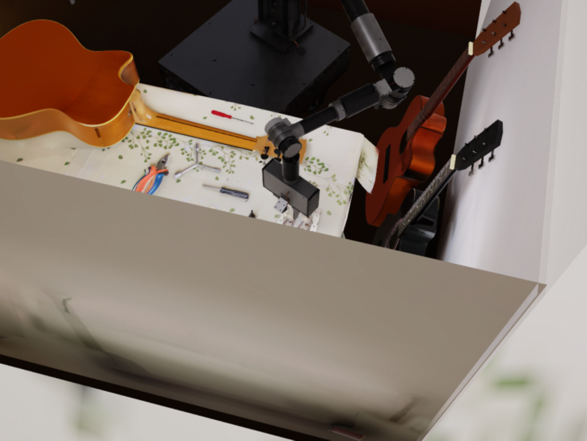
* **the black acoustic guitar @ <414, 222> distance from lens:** 2.09 m
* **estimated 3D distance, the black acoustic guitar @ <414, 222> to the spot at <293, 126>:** 0.63 m
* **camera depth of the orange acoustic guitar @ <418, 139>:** 2.31 m
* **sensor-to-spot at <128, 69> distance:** 2.04 m
